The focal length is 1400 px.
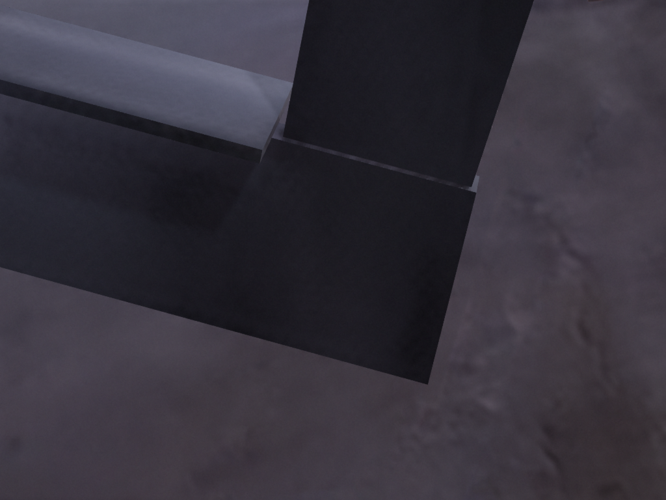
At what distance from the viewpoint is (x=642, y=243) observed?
4.901ft

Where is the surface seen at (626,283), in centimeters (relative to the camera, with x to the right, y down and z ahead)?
(30.0, 3.4, 143.0)

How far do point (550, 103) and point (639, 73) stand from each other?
0.141 meters

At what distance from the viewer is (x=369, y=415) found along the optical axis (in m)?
1.291

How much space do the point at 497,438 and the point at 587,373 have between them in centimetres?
12.5

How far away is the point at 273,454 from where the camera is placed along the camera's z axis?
1.259 metres

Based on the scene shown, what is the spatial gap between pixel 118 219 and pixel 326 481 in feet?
3.078

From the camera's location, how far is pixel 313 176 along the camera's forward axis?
0.290 meters

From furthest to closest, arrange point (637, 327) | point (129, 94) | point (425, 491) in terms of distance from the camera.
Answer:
1. point (637, 327)
2. point (425, 491)
3. point (129, 94)

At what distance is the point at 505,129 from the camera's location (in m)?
1.760

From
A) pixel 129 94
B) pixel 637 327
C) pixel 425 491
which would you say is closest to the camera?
pixel 129 94

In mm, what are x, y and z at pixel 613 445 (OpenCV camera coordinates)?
(244, 170, 1216)

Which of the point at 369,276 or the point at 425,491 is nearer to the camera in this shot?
the point at 369,276

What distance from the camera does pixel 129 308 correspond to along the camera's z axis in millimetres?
1497

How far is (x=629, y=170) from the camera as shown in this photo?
163.3 centimetres

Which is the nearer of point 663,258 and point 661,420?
point 661,420

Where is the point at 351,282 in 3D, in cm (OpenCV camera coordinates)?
(0.4, 0.7, 30.3)

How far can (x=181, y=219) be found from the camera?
0.991ft

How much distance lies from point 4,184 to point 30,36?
1.32 inches

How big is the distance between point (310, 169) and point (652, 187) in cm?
135.7

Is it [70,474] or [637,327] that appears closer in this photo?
[70,474]

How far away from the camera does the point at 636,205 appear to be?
5.129ft

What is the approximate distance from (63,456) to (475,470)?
0.380 m
